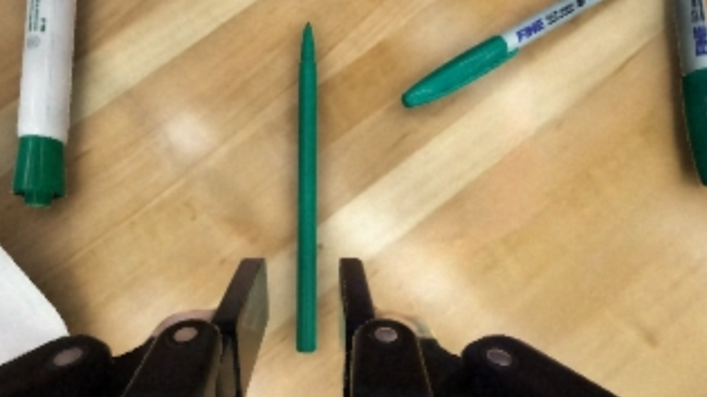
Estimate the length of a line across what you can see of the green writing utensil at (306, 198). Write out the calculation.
Real size: about 14.4 cm
Endpoints: (306, 25), (306, 352)
Size in pixels = 352 - 25 = 327 px
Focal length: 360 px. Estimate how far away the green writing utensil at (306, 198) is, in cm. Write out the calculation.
Depth = focal length * real size / size in pixels = 360 * 14.4 / 327 = 15.9 cm
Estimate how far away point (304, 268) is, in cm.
14.8
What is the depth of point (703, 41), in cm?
15.8
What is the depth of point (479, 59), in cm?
15.6
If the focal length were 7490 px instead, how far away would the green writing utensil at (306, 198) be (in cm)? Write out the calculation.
Depth = focal length * real size / size in pixels = 7490 * 14.4 / 327 = 329.8 cm
